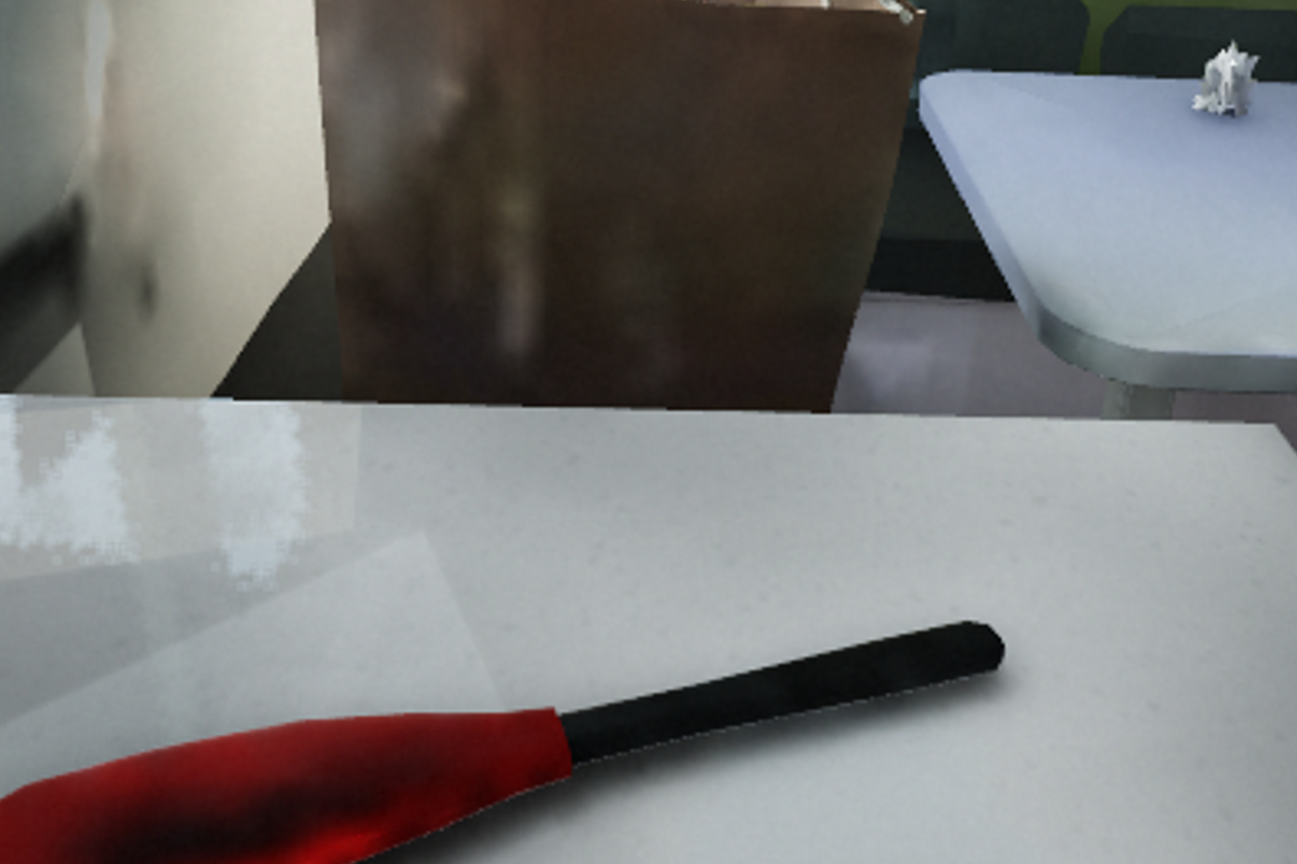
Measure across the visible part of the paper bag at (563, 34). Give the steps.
Physical size ≈ 22.5 cm
Opposite edges: (315, 29), (918, 43)
Size in pixels = √((918 − 315)² + (43 − 29)²) = 603 px
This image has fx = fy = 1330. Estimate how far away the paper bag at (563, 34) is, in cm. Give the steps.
Depth = focal length × physical size ÷ size in pixels = 1330 × 22.5 ÷ 603 = 49.6 cm
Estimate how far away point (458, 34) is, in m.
0.47
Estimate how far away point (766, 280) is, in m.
0.55
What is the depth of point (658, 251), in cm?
52.4
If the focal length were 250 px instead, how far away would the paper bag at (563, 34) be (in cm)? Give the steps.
Depth = focal length × physical size ÷ size in pixels = 250 × 22.5 ÷ 603 = 9.3 cm
